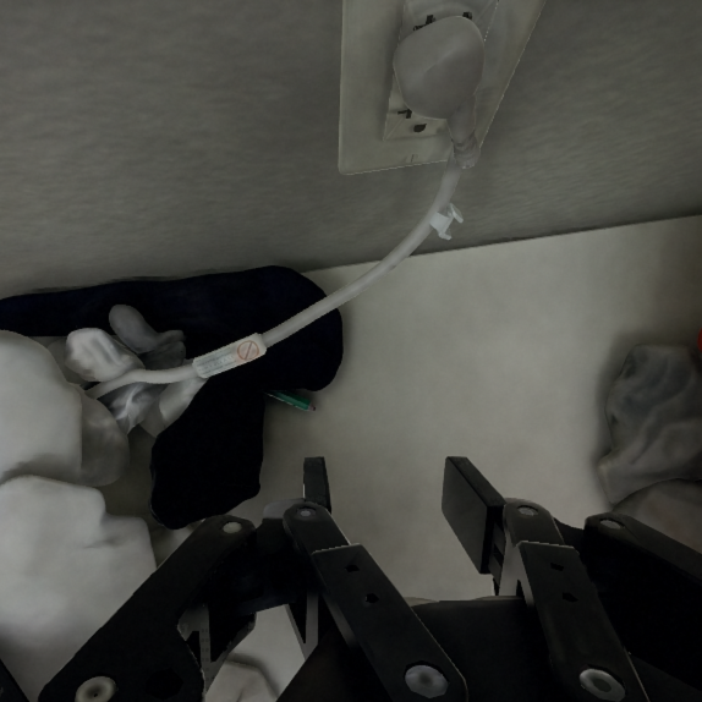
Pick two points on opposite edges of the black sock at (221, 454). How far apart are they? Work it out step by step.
True span ≈ 6.4 cm
Endpoints: (150, 452), (262, 456)
Apparent span = sqrt((262 - 150)^2 + (456 - 452)^2) = 112 px
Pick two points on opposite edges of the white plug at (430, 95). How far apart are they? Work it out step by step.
True span ≈ 2.6 cm
Endpoints: (403, 99), (476, 89)
Apparent span = sqrt((476 - 403)^2 + (99 - 89)^2) = 74 px
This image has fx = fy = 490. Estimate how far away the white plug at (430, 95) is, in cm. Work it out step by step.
Depth = focal length * true span / apparent span = 490 * 2.6 / 74 = 17.2 cm
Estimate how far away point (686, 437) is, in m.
0.280
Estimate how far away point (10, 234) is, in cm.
26.7
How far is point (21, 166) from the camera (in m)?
0.219
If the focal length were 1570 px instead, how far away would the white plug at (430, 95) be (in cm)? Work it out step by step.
Depth = focal length * true span / apparent span = 1570 * 2.6 / 74 = 55.2 cm
